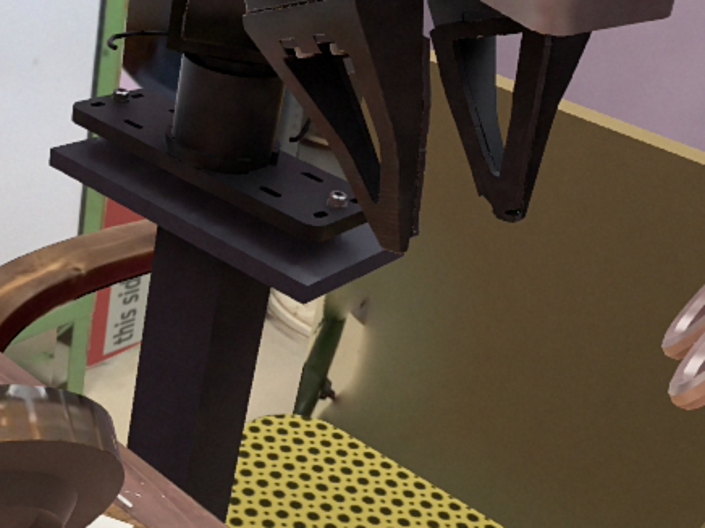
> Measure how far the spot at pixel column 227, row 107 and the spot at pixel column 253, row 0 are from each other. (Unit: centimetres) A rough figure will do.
Around 30 cm, point to point.
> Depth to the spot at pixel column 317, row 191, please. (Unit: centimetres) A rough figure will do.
I'd estimate 65 cm.
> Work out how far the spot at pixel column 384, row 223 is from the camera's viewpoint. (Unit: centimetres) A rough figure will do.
I'd estimate 33 cm.
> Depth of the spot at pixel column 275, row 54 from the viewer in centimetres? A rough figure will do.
The camera is 33 cm from the spot at pixel column 275, row 54.
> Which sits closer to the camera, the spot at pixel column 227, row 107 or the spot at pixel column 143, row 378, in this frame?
the spot at pixel column 227, row 107
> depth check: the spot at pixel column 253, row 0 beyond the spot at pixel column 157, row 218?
No.
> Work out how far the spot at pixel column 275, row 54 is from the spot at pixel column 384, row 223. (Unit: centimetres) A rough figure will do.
Somewhere around 6 cm.
